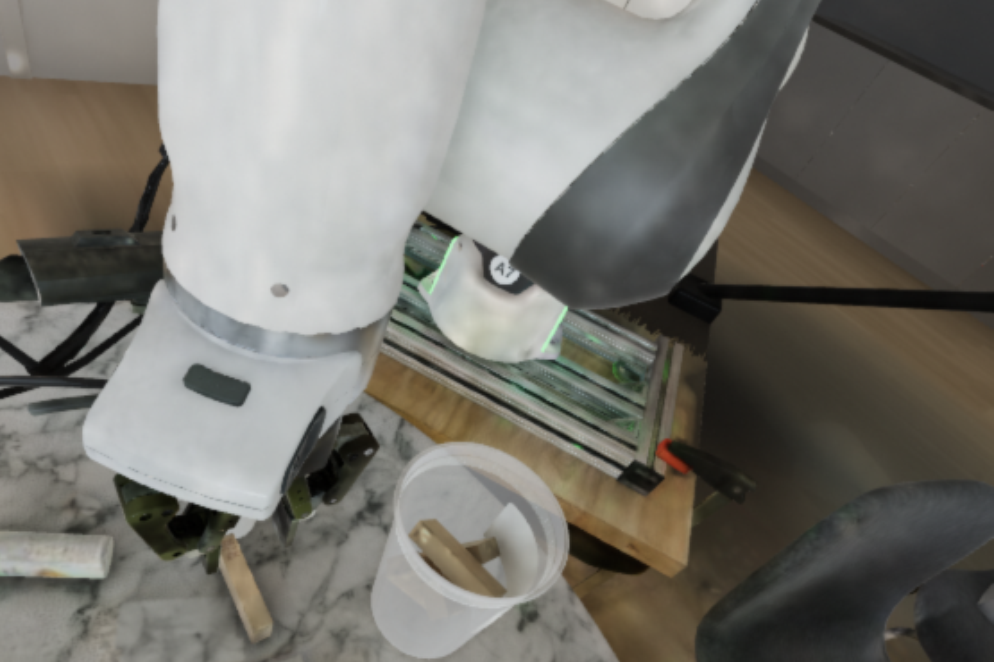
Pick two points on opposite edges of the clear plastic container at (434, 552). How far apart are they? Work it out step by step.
Real size ≈ 15.4 cm
Endpoints: (370, 595), (544, 482)
Size in the image = √((544 − 370)² + (595 − 482)²) = 207 px
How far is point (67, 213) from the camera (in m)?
1.79
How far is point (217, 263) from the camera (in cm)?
18.1
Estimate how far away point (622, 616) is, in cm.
140.4
